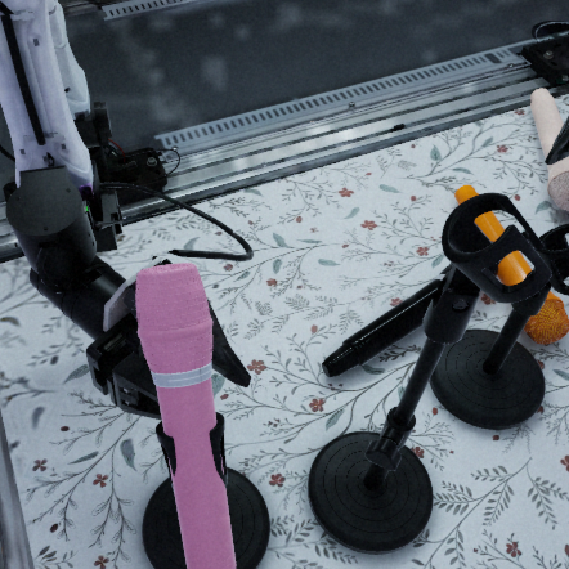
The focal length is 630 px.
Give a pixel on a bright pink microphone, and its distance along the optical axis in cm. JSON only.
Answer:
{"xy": [206, 516], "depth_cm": 38.2}

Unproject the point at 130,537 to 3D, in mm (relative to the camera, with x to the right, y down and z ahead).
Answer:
(-138, 227, 550)

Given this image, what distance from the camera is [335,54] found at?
3.429ft

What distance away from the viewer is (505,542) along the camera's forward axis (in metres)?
0.568

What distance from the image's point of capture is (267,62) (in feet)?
3.362

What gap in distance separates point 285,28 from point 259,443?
0.750m

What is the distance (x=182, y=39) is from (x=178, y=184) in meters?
0.348

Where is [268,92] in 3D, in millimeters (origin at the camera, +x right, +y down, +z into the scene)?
(-26, -290, 975)

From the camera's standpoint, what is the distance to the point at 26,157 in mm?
515

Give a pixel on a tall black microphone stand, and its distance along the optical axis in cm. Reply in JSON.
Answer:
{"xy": [358, 507], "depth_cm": 55.9}

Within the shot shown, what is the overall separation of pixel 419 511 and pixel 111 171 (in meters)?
0.536

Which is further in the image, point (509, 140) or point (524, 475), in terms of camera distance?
point (509, 140)

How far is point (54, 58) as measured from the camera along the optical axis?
0.493 metres

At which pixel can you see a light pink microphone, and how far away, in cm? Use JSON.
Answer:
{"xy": [561, 180], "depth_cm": 81.4}

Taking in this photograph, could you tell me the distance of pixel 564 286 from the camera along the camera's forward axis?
1.709 ft

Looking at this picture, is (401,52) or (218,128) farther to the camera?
(401,52)

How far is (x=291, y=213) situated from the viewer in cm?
81.8

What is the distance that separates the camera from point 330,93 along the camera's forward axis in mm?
974

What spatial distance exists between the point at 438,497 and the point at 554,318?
225 millimetres

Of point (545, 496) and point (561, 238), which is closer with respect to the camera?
point (561, 238)
